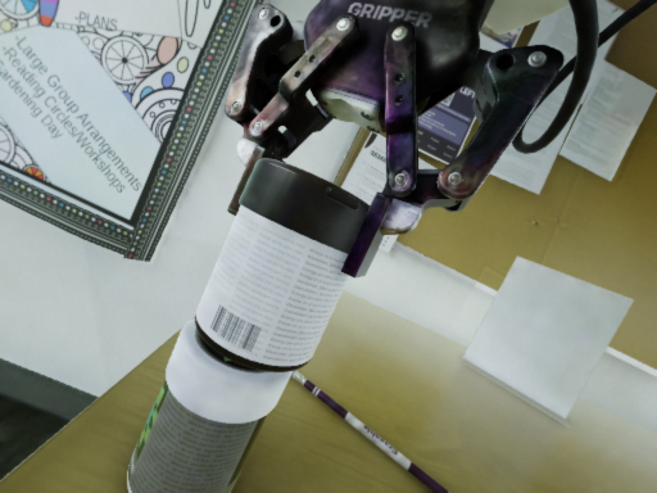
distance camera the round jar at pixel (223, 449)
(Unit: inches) ~4.8 in
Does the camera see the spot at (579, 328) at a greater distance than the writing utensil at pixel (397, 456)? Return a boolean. True
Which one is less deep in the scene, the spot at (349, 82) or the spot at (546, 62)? The spot at (546, 62)
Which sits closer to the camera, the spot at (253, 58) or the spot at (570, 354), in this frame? The spot at (253, 58)
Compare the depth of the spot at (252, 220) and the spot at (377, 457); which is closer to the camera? The spot at (252, 220)
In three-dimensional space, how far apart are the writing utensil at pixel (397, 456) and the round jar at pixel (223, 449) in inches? ~6.7 in
